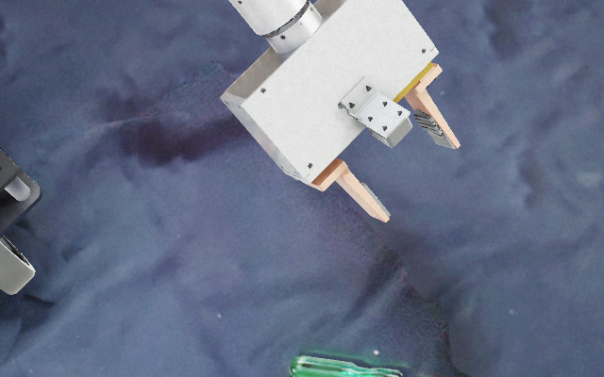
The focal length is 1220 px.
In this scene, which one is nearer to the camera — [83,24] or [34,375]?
[34,375]

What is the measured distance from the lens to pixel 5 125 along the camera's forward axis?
181.0 centimetres

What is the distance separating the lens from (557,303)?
1.65 metres

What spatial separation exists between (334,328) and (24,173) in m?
0.48

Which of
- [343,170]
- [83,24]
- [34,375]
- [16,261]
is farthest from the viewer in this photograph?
[83,24]

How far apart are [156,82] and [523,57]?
53.6cm

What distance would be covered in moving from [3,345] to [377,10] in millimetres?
1005

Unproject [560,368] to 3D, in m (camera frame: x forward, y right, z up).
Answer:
(1.627, 0.343, -0.239)

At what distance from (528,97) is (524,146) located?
0.07 metres

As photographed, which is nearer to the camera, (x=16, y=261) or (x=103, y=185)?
(x=16, y=261)

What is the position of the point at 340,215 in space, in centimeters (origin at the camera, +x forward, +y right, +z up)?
(171.8, 5.4, -3.8)

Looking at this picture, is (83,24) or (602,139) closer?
(602,139)

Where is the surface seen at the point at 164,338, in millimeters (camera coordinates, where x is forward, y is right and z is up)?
(1692, -190, -208)

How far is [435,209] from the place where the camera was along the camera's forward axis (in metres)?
1.71

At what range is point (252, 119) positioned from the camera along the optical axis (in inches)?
34.42

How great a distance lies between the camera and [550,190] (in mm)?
1698

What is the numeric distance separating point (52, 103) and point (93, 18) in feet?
0.48

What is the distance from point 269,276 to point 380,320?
167mm

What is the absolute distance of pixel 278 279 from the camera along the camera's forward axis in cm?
170.0

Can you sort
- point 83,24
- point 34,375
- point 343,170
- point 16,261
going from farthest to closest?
point 83,24 > point 34,375 > point 16,261 > point 343,170

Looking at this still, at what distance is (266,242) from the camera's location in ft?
5.63

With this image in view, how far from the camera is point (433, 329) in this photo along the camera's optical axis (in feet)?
5.44

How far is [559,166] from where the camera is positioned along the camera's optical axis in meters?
1.71
